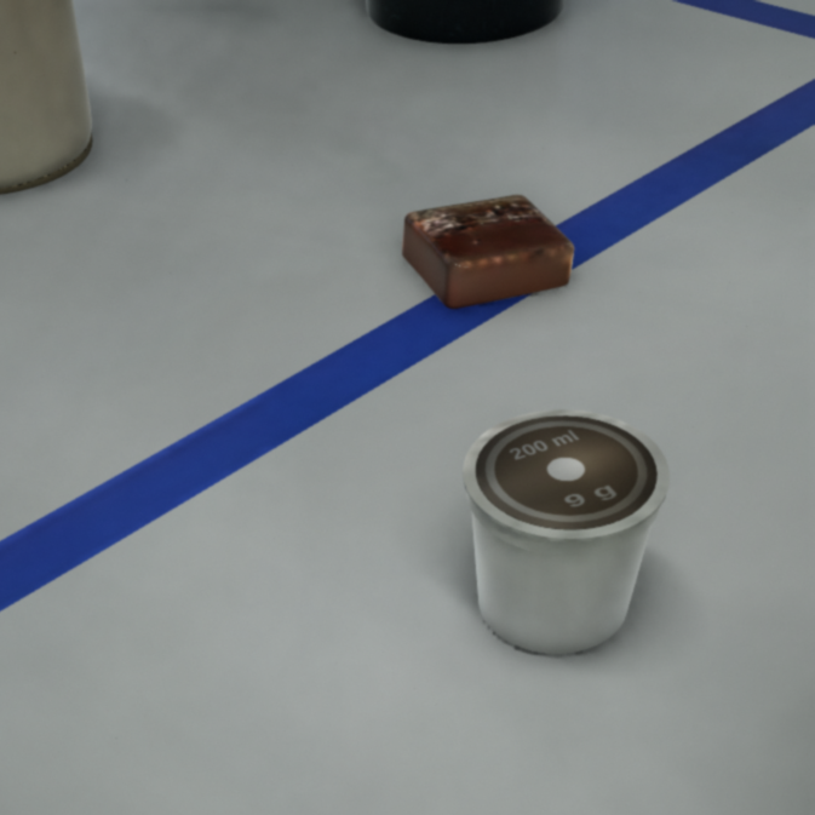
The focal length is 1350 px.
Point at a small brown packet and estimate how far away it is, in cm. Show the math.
Location: (515, 263)
Edges: (409, 264), (567, 237)
Size in the image = √((567 − 409)² + (264 − 237)²) = 160 px
True size ≈ 5.4 cm
Depth = focal length × true size ÷ size in the image = 1350 × 5.4 ÷ 160 = 45.6 cm
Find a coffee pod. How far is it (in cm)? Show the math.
Location: (560, 572)
Edges: (509, 642), (587, 411)
Size in the image = √((587 − 509)² + (642 − 411)²) = 244 px
True size ≈ 5.8 cm
Depth = focal length × true size ÷ size in the image = 1350 × 5.8 ÷ 244 = 32.1 cm
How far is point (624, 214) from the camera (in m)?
0.487
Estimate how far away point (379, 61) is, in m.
0.609
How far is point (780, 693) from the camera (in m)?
0.309
